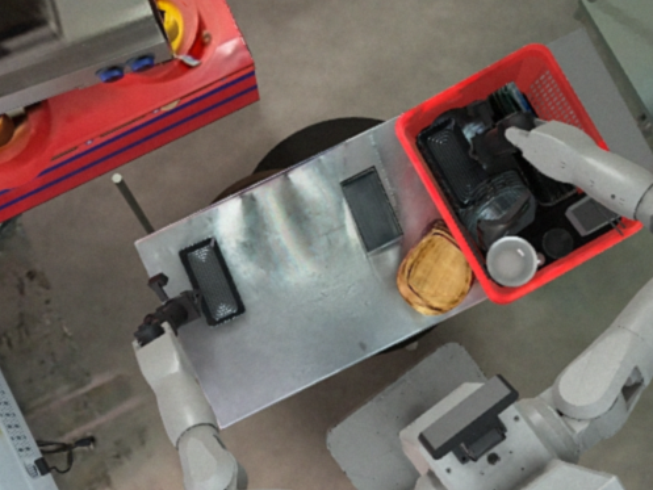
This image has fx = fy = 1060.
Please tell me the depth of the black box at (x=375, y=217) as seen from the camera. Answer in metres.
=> 2.57 meters
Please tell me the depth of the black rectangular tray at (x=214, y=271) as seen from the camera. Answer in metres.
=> 2.63 meters
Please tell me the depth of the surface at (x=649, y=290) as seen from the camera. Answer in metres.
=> 2.00 meters
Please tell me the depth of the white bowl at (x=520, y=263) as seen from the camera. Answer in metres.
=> 2.51 meters
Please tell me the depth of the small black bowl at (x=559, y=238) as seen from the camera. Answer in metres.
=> 2.52 meters
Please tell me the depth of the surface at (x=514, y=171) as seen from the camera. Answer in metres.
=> 2.53 meters
